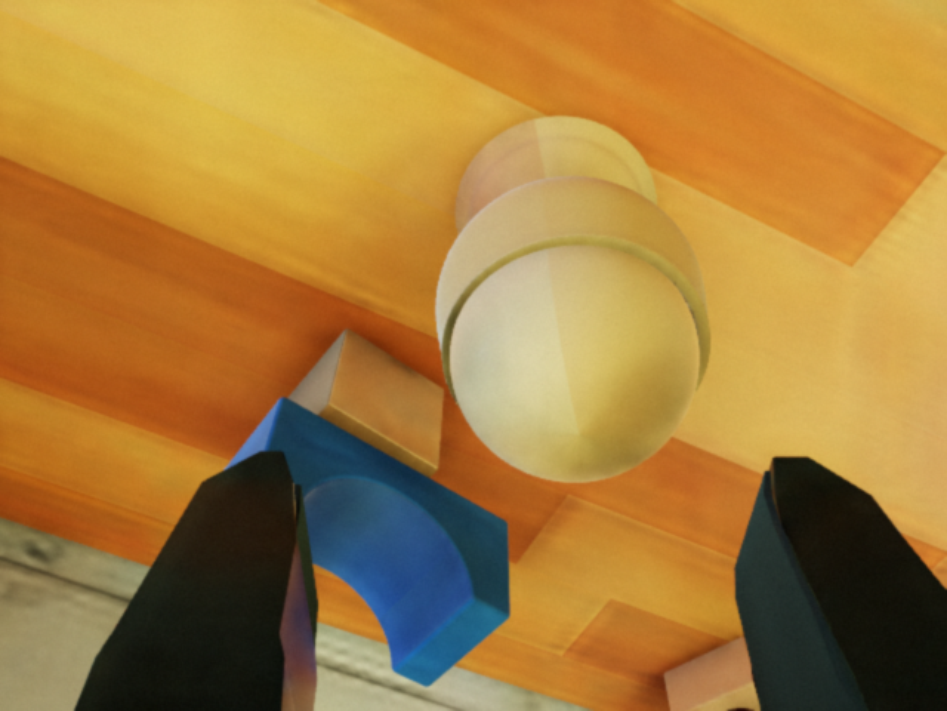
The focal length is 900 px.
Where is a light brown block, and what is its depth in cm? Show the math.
Pixel: (391, 394)
Edge pixels: (317, 363), (440, 432)
Size in pixels = sqrt((440 - 317)**2 + (432 - 363)**2) = 141 px
Real size ~ 3.4 cm
Distance = focal length * real size / size in pixels = 900 * 3.4 / 141 = 21.7 cm
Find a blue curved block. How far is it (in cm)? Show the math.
Pixel: (462, 551)
Edge pixels: (283, 397), (484, 638)
Size in pixels = sqrt((484 - 283)**2 + (638 - 397)**2) = 314 px
Real size ~ 6.5 cm
Distance = focal length * real size / size in pixels = 900 * 6.5 / 314 = 18.6 cm
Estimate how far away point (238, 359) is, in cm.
22.1
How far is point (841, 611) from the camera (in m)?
0.089
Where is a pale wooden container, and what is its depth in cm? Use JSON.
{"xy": [607, 197], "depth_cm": 14.8}
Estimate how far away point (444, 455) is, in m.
0.237
